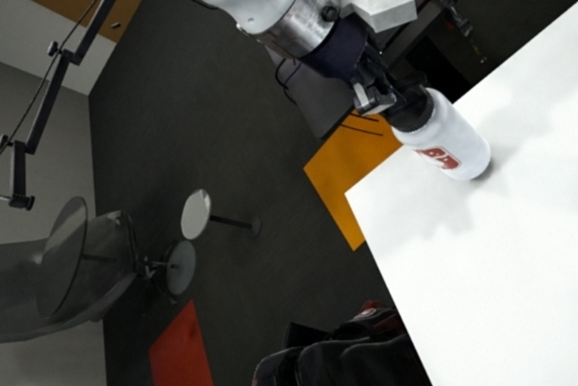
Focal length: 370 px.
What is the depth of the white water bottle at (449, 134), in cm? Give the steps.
True size: about 8.7 cm
Endpoints: (427, 160), (465, 117)
Size in the image = sqrt((465 - 427)^2 + (160 - 117)^2) = 57 px
Depth = focal length * true size / size in the image = 370 * 8.7 / 57 = 56.5 cm
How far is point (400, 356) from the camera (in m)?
0.752
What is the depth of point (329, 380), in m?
0.646
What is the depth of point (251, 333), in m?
2.061
